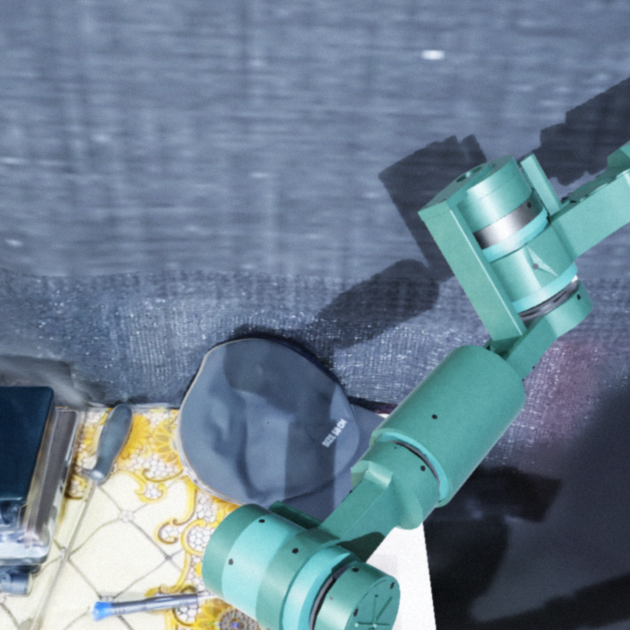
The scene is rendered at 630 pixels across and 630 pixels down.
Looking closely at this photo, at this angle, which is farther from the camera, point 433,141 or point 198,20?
point 433,141

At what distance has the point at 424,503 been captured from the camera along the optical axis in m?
0.48

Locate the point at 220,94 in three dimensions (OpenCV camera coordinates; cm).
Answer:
(-8.7, -20.3, 80.7)

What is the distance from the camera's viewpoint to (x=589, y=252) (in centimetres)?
91.9

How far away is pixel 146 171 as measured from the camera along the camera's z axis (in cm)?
85.3

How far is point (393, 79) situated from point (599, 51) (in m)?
0.19

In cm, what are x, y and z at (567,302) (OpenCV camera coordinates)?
(17.0, -0.8, 58.0)

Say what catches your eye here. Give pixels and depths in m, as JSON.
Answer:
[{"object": "black handled screwdriver", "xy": [112, 610], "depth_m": 0.789}, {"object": "dark handled long screwdriver", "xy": [111, 427], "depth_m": 0.947}]

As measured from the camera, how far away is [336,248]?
0.91m

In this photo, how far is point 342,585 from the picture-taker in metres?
0.42

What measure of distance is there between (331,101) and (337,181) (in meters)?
0.09

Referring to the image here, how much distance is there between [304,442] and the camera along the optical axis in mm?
902

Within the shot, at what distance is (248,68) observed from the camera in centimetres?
79.1

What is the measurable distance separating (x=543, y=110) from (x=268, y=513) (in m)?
0.52

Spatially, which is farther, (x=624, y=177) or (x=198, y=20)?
(x=198, y=20)

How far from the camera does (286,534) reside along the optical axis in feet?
1.48

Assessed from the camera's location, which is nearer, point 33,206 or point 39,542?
point 39,542

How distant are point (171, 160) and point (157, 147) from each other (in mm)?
18
